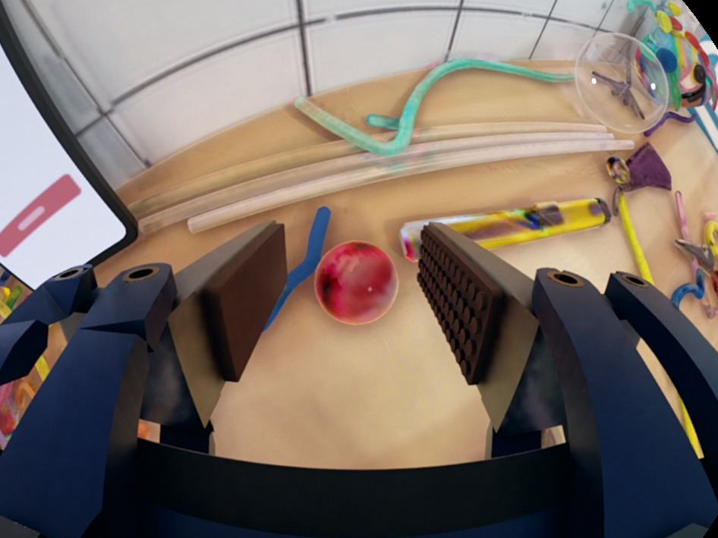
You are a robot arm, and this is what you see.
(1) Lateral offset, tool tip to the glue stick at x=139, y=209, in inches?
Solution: 4.1 in to the left.
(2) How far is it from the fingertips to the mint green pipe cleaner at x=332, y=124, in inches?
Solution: 2.8 in.
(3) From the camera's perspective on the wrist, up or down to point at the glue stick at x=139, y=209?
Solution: Up.
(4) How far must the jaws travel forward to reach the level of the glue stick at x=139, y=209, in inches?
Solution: 1.2 in.
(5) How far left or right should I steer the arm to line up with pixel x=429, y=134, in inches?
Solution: 1.5 in to the right.
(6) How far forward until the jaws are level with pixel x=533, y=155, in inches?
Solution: 2.4 in.
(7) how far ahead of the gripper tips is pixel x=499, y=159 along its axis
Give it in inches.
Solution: 2.3 in.
